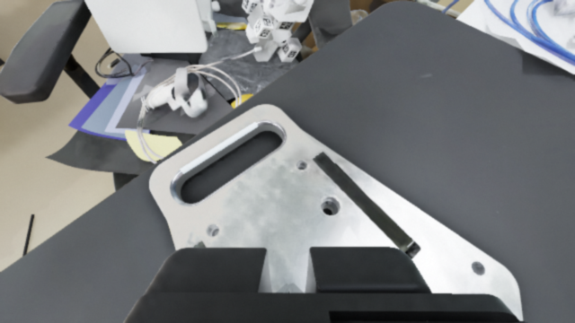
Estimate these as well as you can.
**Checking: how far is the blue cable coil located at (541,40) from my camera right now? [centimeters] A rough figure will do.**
Approx. 30cm.

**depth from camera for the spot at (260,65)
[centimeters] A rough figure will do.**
Approx. 58cm.

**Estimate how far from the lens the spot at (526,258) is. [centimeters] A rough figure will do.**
Approx. 18cm.

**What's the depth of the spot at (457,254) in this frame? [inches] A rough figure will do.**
Approx. 6in.

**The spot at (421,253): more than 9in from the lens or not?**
No.

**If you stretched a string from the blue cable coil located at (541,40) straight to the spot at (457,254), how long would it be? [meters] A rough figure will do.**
Approx. 0.32m.

